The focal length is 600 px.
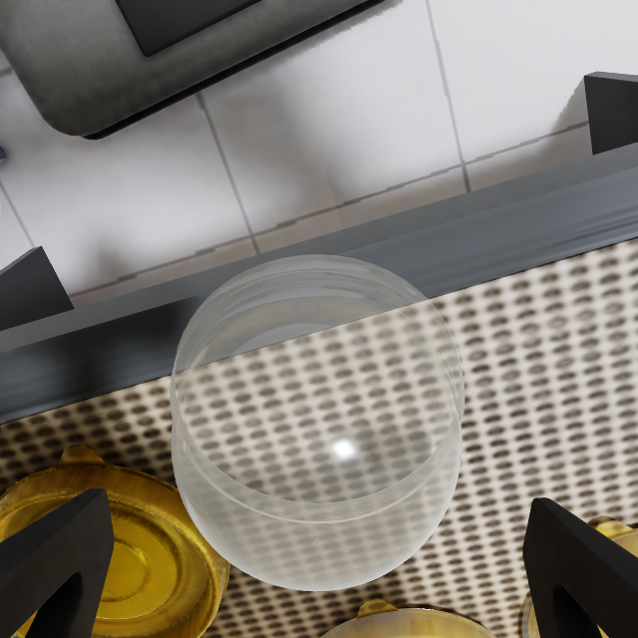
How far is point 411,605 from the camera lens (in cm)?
18.0

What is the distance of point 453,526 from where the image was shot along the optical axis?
16.7cm

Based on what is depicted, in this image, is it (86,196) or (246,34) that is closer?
(246,34)

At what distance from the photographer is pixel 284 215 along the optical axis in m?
0.836

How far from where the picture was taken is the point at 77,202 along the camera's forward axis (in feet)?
2.721

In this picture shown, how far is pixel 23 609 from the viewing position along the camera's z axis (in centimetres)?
8.2

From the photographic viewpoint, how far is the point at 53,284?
85.7cm

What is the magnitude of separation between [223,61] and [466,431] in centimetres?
54.3

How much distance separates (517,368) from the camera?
0.146 metres

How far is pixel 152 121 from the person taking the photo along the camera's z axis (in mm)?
784

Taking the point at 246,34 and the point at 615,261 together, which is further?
the point at 246,34

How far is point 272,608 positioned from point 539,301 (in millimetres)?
120

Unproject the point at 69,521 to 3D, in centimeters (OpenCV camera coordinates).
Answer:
(-4.0, 3.2, 9.5)

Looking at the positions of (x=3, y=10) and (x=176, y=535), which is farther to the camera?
(x=3, y=10)

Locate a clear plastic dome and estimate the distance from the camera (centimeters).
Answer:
(289, 381), 10.3 centimeters

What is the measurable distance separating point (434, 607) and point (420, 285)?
0.342 feet

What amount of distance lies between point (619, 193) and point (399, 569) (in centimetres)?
11.7

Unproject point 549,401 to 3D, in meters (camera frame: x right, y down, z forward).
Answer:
(0.058, 0.021, 0.150)
